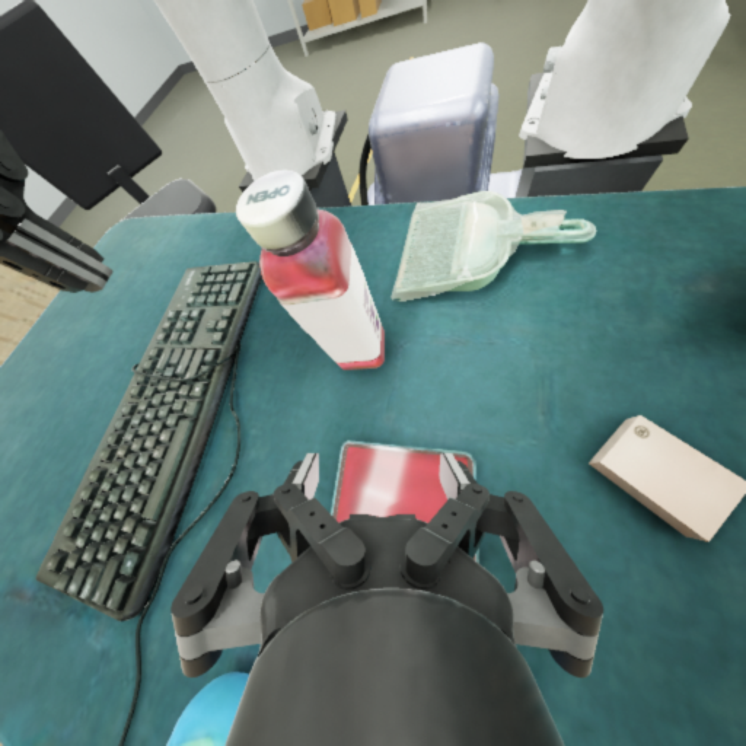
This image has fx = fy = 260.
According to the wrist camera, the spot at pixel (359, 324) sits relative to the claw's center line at four inches up.
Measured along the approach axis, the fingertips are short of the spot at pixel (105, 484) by four inches.
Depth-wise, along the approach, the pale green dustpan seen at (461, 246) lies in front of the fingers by six inches.
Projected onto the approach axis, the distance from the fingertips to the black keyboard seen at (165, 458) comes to four inches.
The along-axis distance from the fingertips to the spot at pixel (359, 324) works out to two inches.
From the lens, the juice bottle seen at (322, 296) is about seven inches away.
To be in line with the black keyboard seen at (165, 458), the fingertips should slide ten inches left.
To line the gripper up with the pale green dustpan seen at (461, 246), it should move four inches right and seven inches up.
